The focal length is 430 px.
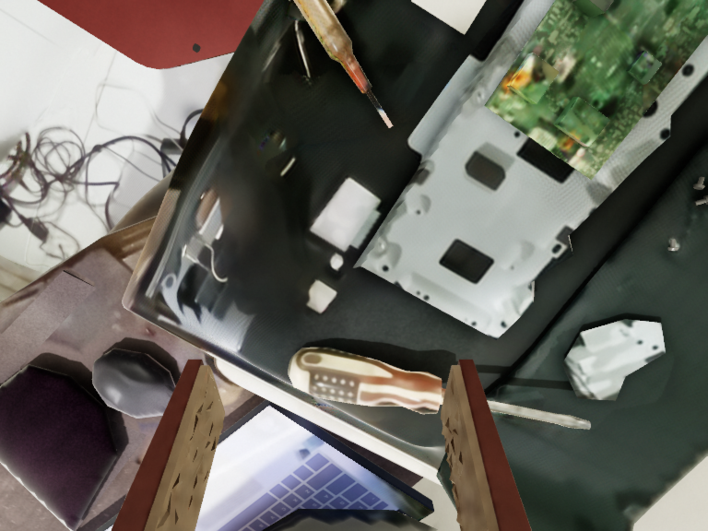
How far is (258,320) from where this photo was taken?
11.77 inches

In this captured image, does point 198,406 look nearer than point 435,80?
Yes

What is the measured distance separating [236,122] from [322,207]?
0.240 feet

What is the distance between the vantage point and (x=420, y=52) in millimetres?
239

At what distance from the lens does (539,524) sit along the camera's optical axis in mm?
330

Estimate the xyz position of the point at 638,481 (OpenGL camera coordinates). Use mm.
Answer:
(225, -171, -340)

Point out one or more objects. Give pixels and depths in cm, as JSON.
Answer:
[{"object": "amber screwdriver", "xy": [328, 32], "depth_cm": 22.4}, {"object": "small silvery bracket", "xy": [636, 340], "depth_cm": 28.9}, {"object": "dark grey computer mouse", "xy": [127, 371], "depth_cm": 47.4}, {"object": "silvery metal plate", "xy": [504, 211], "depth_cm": 25.9}, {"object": "dark purple cloth", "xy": [68, 461], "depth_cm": 51.2}]

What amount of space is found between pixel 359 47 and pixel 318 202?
0.297 feet

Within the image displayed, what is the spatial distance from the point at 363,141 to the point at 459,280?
0.106 m

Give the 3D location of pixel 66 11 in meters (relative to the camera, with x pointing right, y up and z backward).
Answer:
(-0.471, 0.417, -0.707)

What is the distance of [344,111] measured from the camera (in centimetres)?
25.0

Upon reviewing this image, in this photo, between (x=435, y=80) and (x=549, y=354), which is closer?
(x=435, y=80)

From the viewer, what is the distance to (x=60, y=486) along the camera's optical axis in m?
0.526

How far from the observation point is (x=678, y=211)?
0.263 m

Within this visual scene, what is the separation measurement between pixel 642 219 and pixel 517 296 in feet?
0.285

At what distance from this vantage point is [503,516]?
8.0cm

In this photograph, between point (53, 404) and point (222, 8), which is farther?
point (222, 8)

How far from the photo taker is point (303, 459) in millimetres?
477
